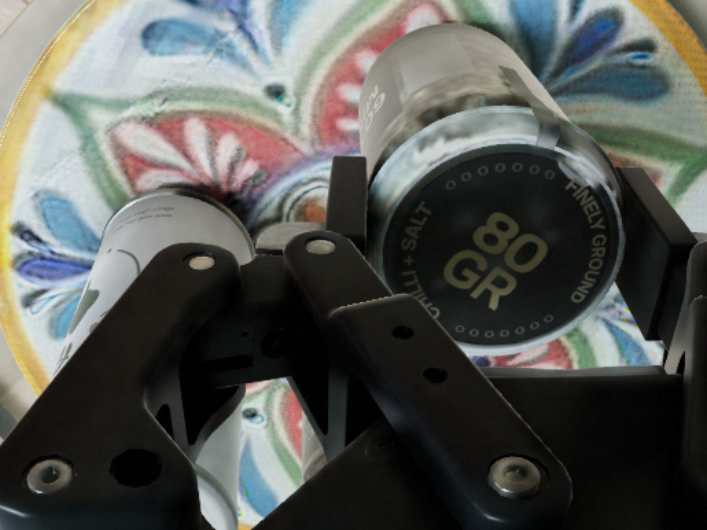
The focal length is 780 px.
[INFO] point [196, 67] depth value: 217 mm.
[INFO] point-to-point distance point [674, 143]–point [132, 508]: 204 mm.
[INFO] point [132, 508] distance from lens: 77 mm.
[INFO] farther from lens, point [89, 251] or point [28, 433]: Point [89, 251].
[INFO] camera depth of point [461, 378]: 90 mm.
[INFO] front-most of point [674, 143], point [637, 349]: Point [674, 143].
